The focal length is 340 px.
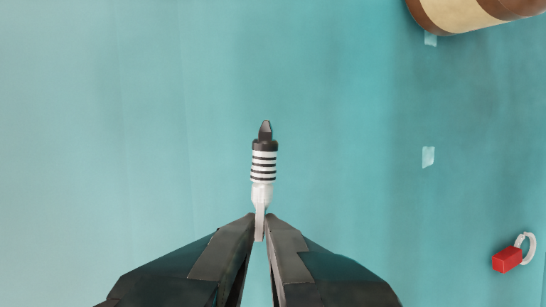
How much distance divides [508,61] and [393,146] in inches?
5.22

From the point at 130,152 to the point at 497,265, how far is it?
1.054ft

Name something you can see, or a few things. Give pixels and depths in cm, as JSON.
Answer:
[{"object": "ring", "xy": [509, 256], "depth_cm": 30.3}, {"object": "striped plug", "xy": [264, 168], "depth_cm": 14.9}]

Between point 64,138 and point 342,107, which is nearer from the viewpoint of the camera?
point 64,138

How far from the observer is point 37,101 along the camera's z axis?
0.183 meters

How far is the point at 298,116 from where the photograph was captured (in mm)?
233

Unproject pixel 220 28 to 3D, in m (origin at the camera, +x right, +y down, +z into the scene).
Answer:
(-0.033, -0.077, 0.209)

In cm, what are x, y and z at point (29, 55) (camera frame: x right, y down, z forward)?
(-12.9, -5.2, 17.9)

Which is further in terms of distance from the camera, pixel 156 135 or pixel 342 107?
pixel 342 107

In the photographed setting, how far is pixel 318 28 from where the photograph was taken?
0.230 metres

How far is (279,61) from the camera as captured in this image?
8.81 inches

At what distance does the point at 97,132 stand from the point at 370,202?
0.195 m

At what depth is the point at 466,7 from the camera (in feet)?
0.688

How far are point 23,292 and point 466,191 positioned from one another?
1.079 ft

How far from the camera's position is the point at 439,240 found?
0.955 ft

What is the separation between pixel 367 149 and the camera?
0.837 feet

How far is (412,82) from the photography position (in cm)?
26.0

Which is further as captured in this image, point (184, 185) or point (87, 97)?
point (184, 185)
